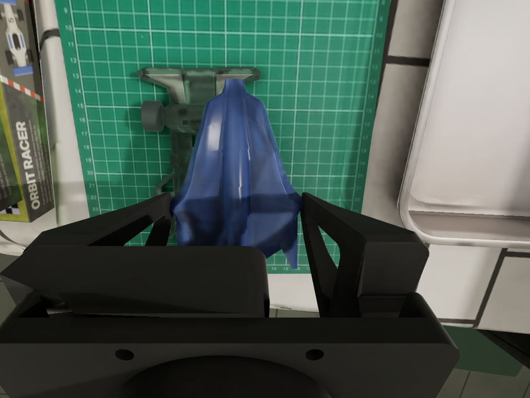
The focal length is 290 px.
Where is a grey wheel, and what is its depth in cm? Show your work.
Position in the image: (153, 119)
Edge pixels: (152, 100), (152, 131)
Span in pixels = 131 - 100 = 31 px
True span ~ 2.1 cm
Depth = focal length * true span / span in pixels = 290 * 2.1 / 31 = 19.6 cm
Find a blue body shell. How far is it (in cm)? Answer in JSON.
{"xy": [210, 201], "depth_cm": 15.7}
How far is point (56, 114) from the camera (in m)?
0.210
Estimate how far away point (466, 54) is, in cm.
20.1
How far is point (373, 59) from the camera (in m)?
0.200
